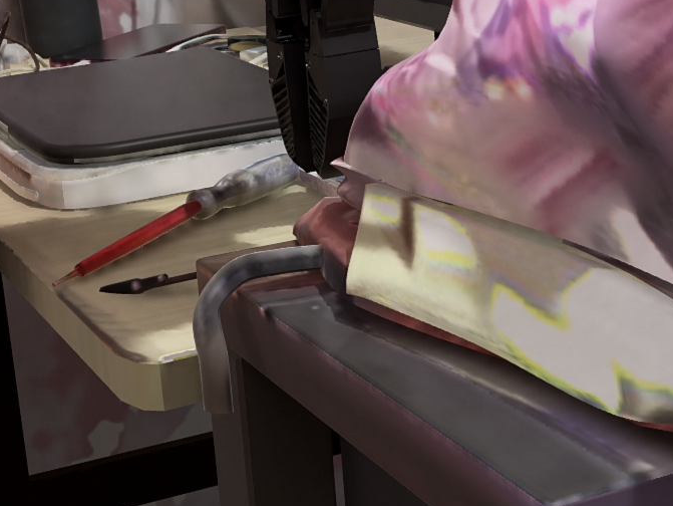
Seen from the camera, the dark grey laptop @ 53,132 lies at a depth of 0.983 m.
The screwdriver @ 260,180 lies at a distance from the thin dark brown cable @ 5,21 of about 0.347 m.
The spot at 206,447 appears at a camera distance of 1.555 m.
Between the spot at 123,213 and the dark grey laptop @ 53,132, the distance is 0.087 m.
